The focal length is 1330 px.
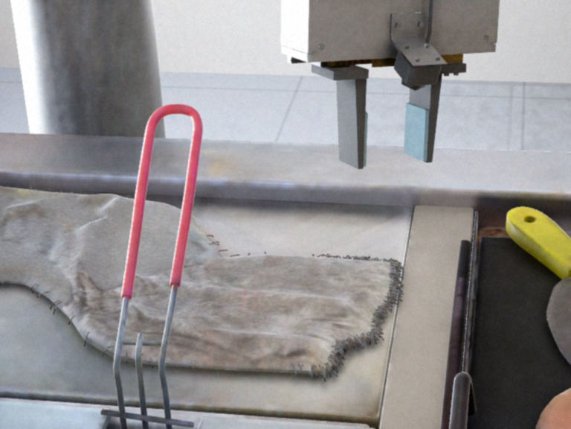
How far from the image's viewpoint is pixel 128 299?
859 mm

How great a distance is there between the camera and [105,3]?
141.8 centimetres

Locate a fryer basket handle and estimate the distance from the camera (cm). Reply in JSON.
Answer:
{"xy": [179, 241], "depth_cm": 88.0}

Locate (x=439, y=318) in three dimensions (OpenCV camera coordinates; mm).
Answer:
(111, 75, 960)

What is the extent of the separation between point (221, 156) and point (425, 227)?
7.91 inches

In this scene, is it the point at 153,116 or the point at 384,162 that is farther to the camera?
the point at 384,162

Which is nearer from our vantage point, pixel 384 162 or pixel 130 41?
pixel 384 162

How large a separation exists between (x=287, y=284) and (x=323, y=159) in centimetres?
18.9

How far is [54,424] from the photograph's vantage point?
2.810 feet

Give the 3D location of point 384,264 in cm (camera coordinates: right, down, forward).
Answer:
(7.5, 3.8, 101.6)

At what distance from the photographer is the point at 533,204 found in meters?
1.094

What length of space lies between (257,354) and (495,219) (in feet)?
0.951

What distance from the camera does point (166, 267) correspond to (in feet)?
3.365

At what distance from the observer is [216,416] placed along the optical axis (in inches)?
33.74

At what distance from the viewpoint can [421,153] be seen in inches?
38.00

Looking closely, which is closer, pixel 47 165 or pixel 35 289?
pixel 35 289

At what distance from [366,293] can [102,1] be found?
58.0 centimetres

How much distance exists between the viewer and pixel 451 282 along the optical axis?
1002 mm

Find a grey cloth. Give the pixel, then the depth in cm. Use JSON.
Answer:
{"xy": [292, 316], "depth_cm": 95.1}
